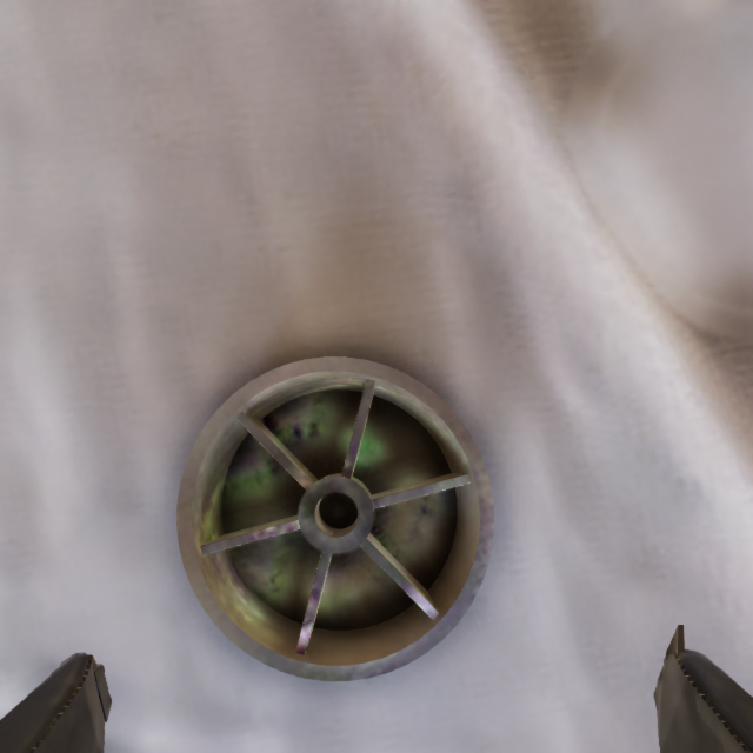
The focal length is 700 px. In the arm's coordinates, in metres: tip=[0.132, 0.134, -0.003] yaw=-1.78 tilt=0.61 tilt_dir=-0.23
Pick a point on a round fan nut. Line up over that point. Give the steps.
Round fan nut: at (307, 553)
Where the gripper would land: (381, 637)
Gap right in the picture ≈ -0.014 m
Gap up in the picture ≈ 0.013 m
Picture right, in the arm's axes = (cos(yaw), sin(yaw)) = (cos(-1.78), sin(-1.78)) = (-0.208, -0.978)
Picture up, in the arm's axes = (-sin(yaw), cos(yaw)) = (0.978, -0.208)
Move = gap right × picture right + gap up × picture up = -0.014 × (-0.208, -0.978) + 0.013 × (0.978, -0.208) = (0.016, 0.011) m
Target = tip + move = (0.132, 0.134) + (0.016, 0.011) = (0.148, 0.145) m
Distance to move = √(0.016² + 0.011²) = 0.019 m
Already lined up (within 0.02 m)? 0.019 < 0.02, so yes
